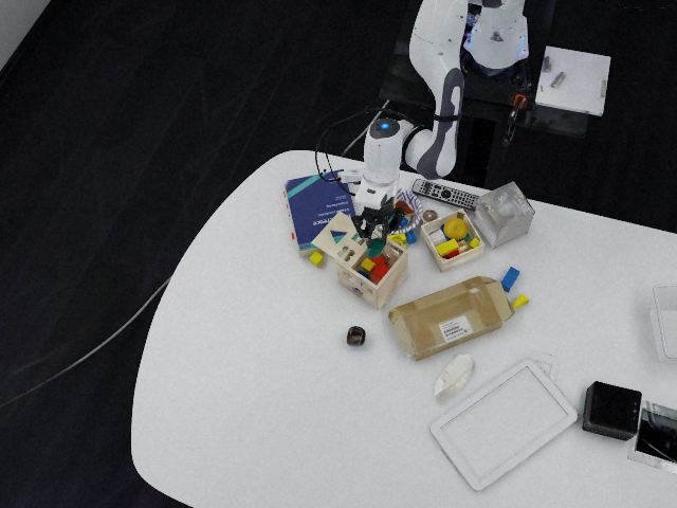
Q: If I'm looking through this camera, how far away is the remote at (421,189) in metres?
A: ~2.21m
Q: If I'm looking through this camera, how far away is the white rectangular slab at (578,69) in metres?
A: ~2.21m
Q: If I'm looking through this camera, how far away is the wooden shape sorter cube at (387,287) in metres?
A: ~2.01m
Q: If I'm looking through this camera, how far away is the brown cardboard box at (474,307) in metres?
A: ~2.00m
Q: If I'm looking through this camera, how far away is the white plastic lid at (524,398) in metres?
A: ~1.93m
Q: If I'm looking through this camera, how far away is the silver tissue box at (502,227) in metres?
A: ~2.02m
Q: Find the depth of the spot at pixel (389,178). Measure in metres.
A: ~1.76m
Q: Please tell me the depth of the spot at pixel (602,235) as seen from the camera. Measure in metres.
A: ~2.14m
